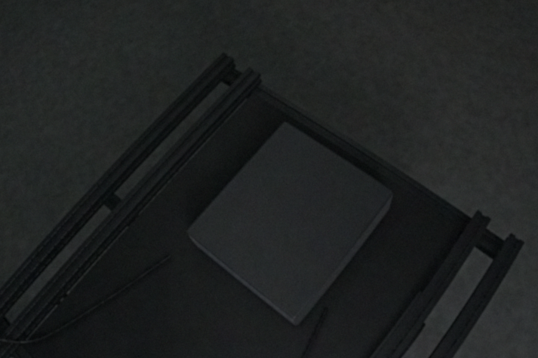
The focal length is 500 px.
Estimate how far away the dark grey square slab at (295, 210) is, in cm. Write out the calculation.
Actual size ≈ 26.4 cm
Opposite edges: (239, 280), (339, 156)
Size in the image = √((339 - 239)² + (280 - 156)²) = 159 px
Depth = focal length · actual size / size in the image = 500 · 26.4 / 159 = 83.0 cm
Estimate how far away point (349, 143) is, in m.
0.912
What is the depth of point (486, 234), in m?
0.789
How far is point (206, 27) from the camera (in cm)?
208.5
